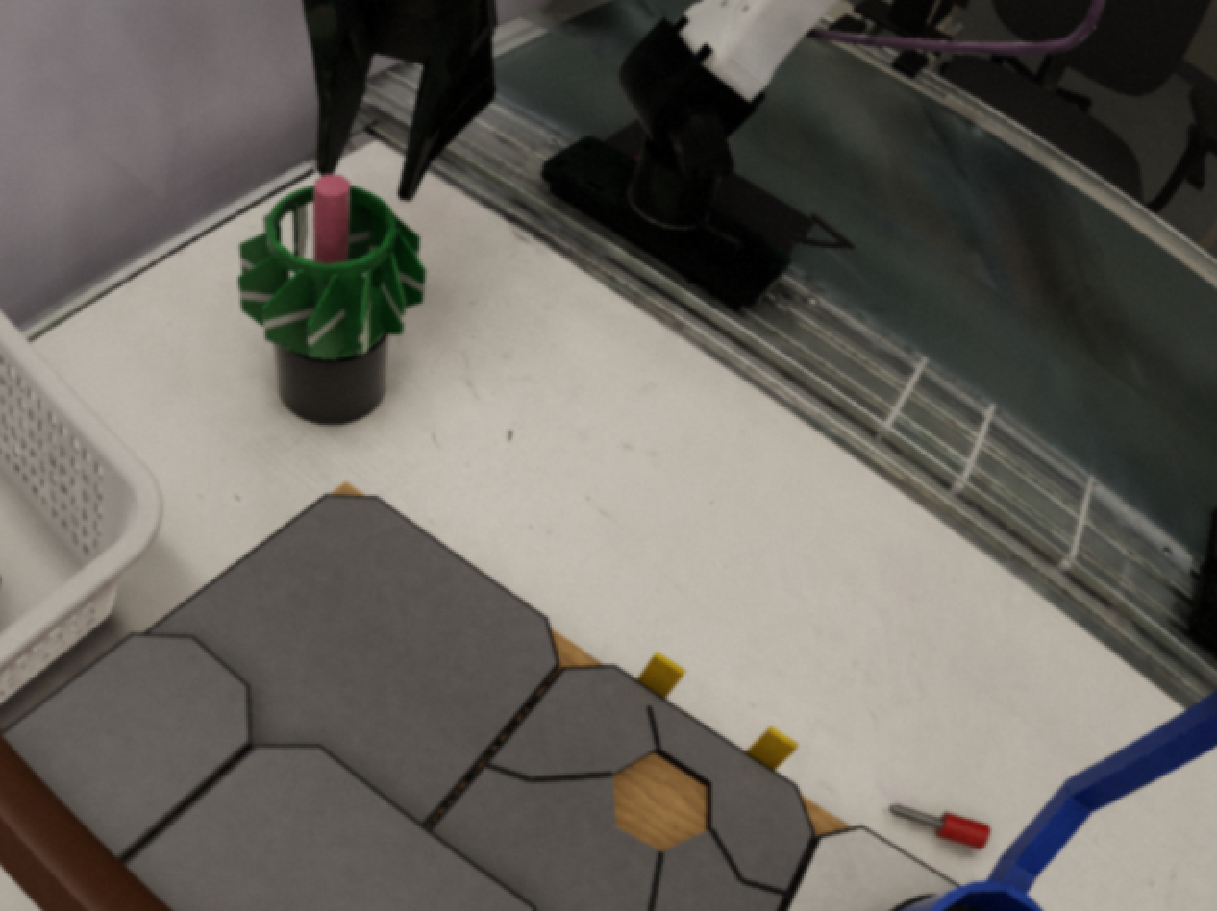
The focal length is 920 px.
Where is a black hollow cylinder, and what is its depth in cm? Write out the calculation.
Position in the image: (354, 389)
Endpoints: (277, 387), (388, 377)
Size in pixels = √((388 - 277)² + (387 - 377)²) = 111 px
Actual size ≈ 6.7 cm
Distance = focal length × actual size / size in pixels = 920 × 6.7 / 111 = 55.5 cm
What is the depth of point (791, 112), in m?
0.85
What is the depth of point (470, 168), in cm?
74.2
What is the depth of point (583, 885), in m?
0.28
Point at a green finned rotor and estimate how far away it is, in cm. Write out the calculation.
Position in the image: (320, 310)
Endpoints: (242, 272), (426, 272)
Size in pixels = 426 - 242 = 184 px
Actual size ≈ 9.8 cm
Distance = focal length × actual size / size in pixels = 920 × 9.8 / 184 = 49.0 cm
